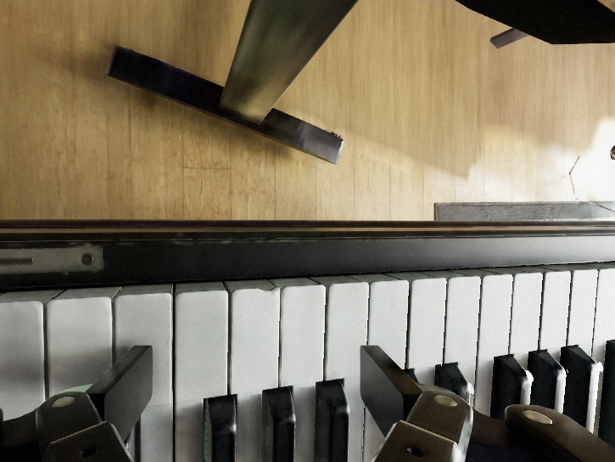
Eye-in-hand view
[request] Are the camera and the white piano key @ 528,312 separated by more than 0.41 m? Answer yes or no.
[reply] No
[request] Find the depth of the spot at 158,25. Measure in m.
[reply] 0.763 m from the camera.
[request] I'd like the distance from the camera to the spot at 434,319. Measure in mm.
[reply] About 176 mm.
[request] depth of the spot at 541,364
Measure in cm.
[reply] I'd estimate 20.4 cm.
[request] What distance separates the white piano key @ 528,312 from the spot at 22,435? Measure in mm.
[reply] I'd say 242 mm.
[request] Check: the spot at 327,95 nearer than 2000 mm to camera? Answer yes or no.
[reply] Yes
